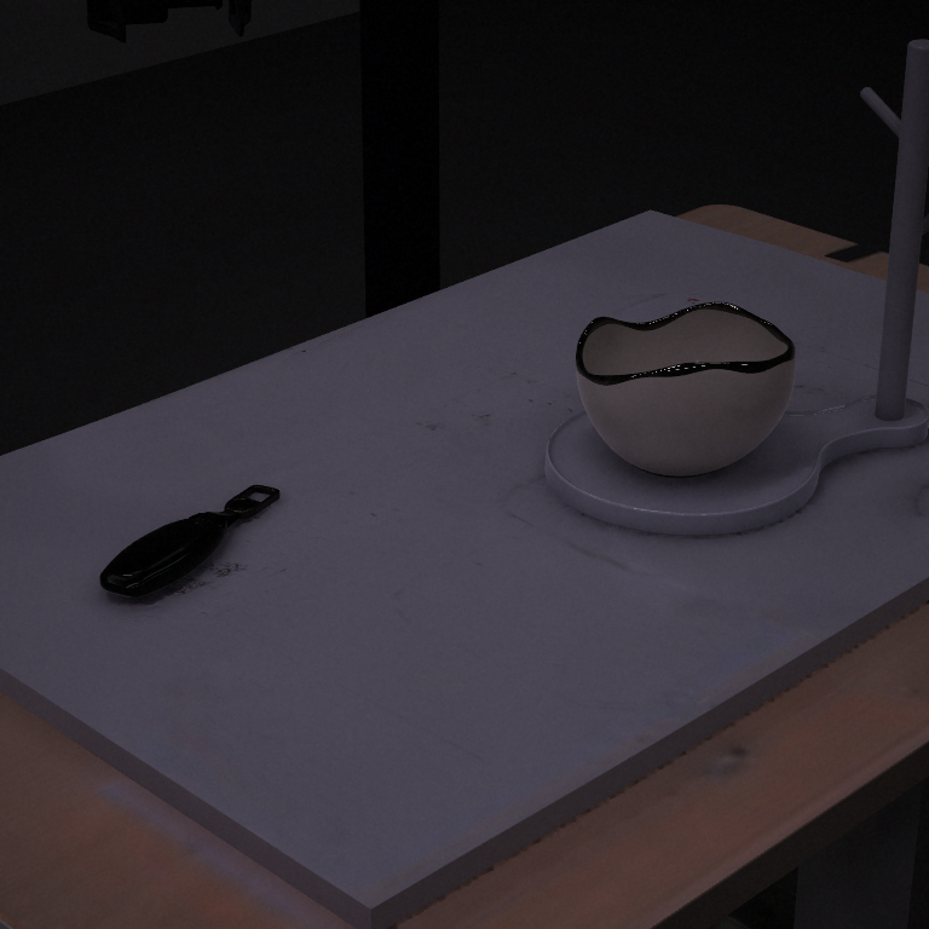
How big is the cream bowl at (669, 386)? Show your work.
Actual size ≈ 12.8 cm
Opposite edges: (583, 405), (794, 377)
Size in the image = √((794 - 583)² + (405 - 377)²) = 213 px
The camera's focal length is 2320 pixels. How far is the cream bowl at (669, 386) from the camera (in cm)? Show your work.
Depth = focal length · actual size / size in the image = 2320 · 12.8 / 213 = 139.4 cm
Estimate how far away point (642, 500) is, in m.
1.395
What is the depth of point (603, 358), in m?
1.466
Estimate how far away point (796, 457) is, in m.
1.447
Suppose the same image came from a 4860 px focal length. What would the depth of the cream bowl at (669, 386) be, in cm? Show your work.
Depth = focal length · actual size / size in the image = 4860 · 12.8 / 213 = 292.1 cm
